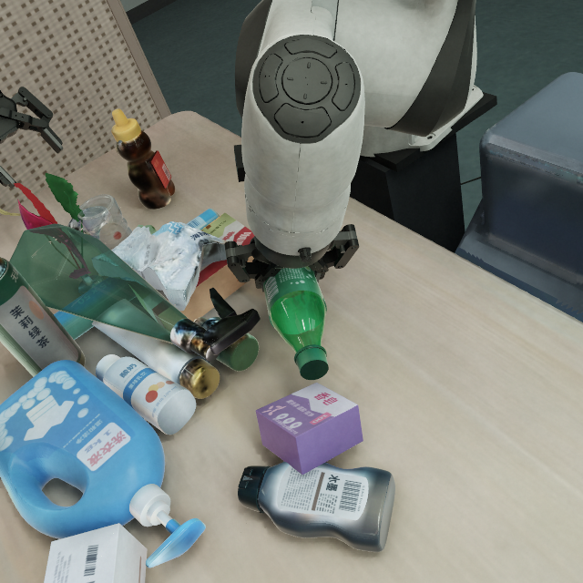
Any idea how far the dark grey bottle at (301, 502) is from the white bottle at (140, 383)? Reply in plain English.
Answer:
Looks like 8.9 inches.
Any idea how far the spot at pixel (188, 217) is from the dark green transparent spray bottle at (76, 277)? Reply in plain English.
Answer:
Looks like 11.3 inches.
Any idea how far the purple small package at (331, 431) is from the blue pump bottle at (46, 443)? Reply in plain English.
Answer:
Looks like 11.3 inches.
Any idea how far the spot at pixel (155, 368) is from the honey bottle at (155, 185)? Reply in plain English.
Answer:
Looks like 14.4 inches.
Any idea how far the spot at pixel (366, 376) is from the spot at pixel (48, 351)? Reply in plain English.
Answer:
Looks like 14.3 inches.
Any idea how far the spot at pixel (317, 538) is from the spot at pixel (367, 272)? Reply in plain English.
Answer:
Looks like 12.7 inches.
